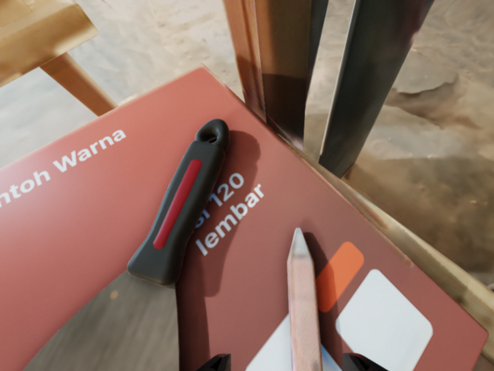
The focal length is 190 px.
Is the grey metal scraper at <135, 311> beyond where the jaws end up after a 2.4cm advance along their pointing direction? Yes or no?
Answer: Yes.
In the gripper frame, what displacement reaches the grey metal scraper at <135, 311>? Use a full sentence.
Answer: The hand-frame displacement from the fingertips to the grey metal scraper at <135, 311> is 8.4cm left, 1.3cm down and 4.0cm forward.
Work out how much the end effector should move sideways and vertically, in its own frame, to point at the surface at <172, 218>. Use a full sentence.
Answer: The alignment correction needed for the surface at <172, 218> in the gripper's frame is 6.7cm left and 3.9cm up.
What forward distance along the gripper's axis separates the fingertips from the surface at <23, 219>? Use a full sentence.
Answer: Along the tool axis, the surface at <23, 219> sits beyond the tool tip by 7.8cm.
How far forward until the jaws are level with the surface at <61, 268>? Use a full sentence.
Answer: Along the gripper's pointing direction, the surface at <61, 268> lies ahead of the fingertips by 6.1cm.
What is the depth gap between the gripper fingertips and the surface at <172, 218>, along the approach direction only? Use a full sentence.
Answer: Along where the gripper points, the separation between its tips and the surface at <172, 218> is 5.7cm.
